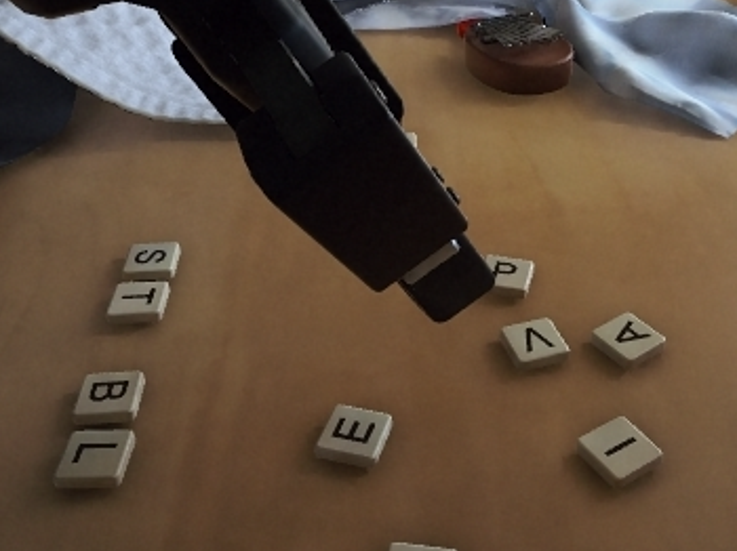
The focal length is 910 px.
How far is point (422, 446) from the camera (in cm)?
27.4
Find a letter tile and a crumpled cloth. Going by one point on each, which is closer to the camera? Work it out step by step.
Letter tile: at (626, 331), depth: about 31.0 cm
Crumpled cloth: at (693, 43), depth: about 49.1 cm
Depths: 31.0 < 49.1
Answer: letter tile
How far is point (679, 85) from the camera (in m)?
0.48
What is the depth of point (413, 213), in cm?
18.8
